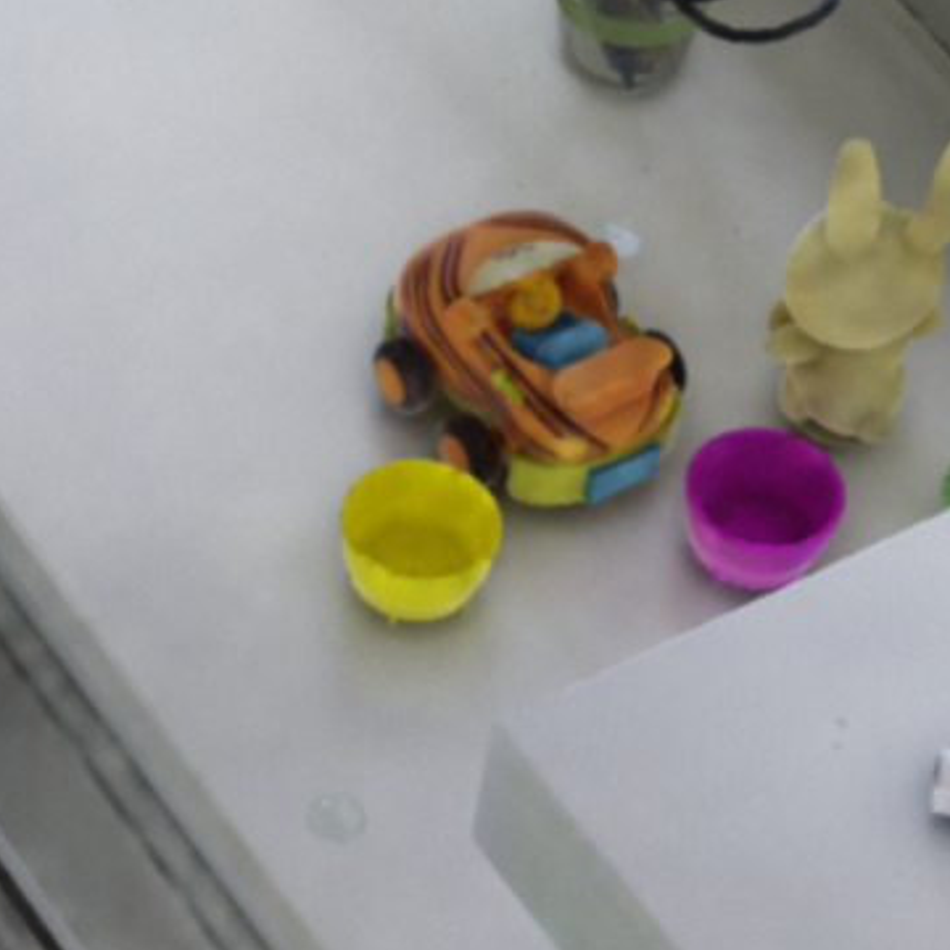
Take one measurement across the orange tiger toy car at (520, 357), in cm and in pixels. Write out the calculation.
True span ~ 11.8 cm
Endpoints: (442, 235), (609, 495)
Span in pixels = sqrt((609 - 442)**2 + (495 - 235)**2) = 309 px
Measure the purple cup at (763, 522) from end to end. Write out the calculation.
True span ~ 6.2 cm
Endpoints: (763, 427), (763, 588)
Span in pixels = 588 - 427 = 161 px
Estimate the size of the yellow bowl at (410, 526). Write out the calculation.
True span ~ 6.1 cm
Endpoints: (343, 549), (501, 528)
Span in pixels = sqrt((501 - 343)**2 + (549 - 528)**2) = 159 px
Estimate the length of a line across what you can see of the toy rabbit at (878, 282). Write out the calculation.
True span ~ 5.8 cm
Endpoints: (789, 254), (936, 300)
Span in pixels = sqrt((936 - 789)**2 + (300 - 254)**2) = 154 px
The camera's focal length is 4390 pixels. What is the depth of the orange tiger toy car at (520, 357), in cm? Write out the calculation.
Depth = focal length * true span / span in pixels = 4390 * 11.8 / 309 = 167.6 cm
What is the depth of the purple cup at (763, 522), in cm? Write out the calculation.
Depth = focal length * true span / span in pixels = 4390 * 6.2 / 161 = 169.1 cm
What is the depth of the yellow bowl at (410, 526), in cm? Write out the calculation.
Depth = focal length * true span / span in pixels = 4390 * 6.1 / 159 = 168.4 cm
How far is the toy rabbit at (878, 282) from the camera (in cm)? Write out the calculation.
Depth = focal length * true span / span in pixels = 4390 * 5.8 / 154 = 165.3 cm
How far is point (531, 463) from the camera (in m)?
1.624
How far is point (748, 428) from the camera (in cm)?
163.4
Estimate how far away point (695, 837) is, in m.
1.302
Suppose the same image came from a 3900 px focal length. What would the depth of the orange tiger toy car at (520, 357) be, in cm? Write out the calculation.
Depth = focal length * true span / span in pixels = 3900 * 11.8 / 309 = 148.9 cm
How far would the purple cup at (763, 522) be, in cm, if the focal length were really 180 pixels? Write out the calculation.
Depth = focal length * true span / span in pixels = 180 * 6.2 / 161 = 6.9 cm
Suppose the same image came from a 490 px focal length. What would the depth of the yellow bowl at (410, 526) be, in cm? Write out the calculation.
Depth = focal length * true span / span in pixels = 490 * 6.1 / 159 = 18.8 cm
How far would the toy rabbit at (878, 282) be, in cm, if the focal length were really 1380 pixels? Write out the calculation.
Depth = focal length * true span / span in pixels = 1380 * 5.8 / 154 = 52.0 cm
